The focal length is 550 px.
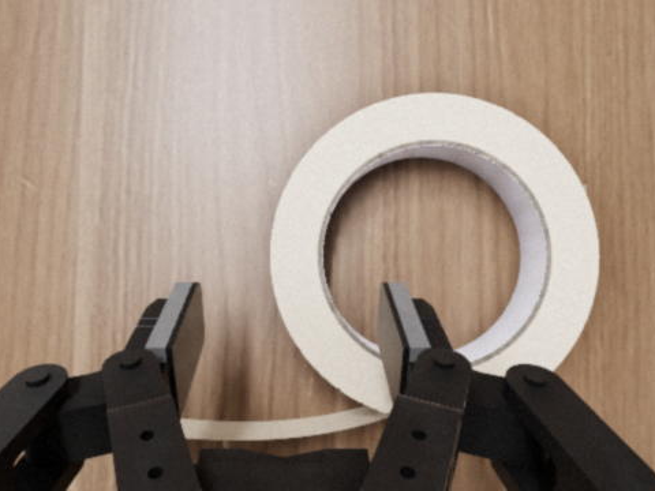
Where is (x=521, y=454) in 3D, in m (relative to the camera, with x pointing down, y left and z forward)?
(0.045, -0.042, 0.121)

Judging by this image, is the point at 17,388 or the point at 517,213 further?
the point at 517,213

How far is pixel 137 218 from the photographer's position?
0.709 feet

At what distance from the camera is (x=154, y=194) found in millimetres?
217

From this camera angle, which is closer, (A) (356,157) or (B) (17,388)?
(B) (17,388)

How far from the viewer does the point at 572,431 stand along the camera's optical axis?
4.15 inches

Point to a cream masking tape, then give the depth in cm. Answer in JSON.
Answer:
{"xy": [562, 274], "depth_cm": 19.8}

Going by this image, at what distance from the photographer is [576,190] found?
198mm

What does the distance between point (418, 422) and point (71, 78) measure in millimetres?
195

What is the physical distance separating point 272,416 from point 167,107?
131 millimetres

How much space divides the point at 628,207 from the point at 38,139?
237 millimetres

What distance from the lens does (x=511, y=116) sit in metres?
0.20

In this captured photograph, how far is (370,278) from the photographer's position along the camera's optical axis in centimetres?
21.9

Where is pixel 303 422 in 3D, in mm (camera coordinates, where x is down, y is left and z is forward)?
(68, 9, 211)

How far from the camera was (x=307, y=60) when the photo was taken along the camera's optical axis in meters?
0.22

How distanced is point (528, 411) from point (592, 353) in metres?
0.13

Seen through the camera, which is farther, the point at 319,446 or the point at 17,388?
the point at 319,446

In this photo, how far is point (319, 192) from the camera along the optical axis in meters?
0.20
